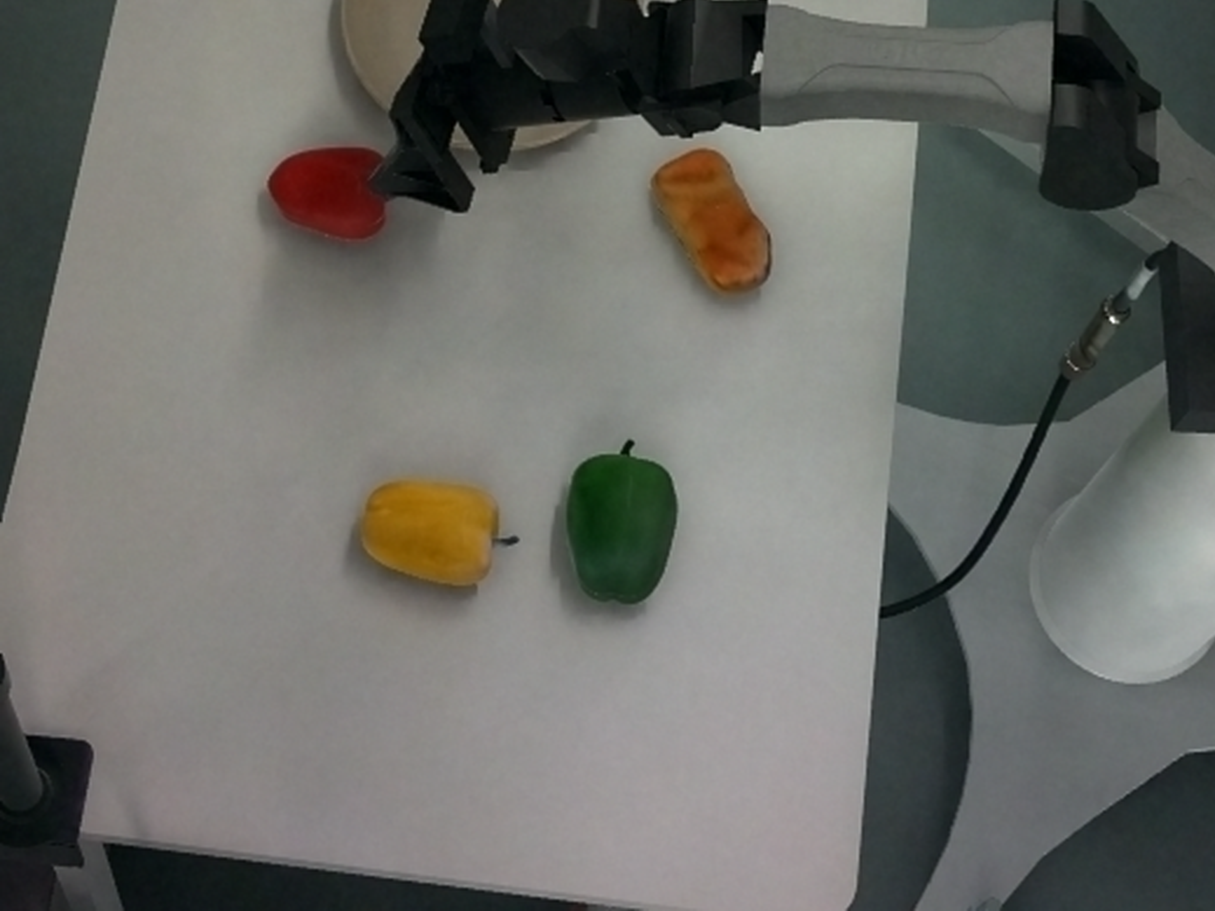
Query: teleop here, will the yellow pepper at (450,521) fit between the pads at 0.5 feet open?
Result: Yes
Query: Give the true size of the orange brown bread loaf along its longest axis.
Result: Approximately 0.4 feet
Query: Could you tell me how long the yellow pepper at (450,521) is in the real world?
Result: Approximately 0.3 feet
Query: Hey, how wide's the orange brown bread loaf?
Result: Approximately 0.2 feet
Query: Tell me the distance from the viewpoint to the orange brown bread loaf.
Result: Approximately 6.5 feet
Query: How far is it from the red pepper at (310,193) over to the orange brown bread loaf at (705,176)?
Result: Approximately 0.9 feet
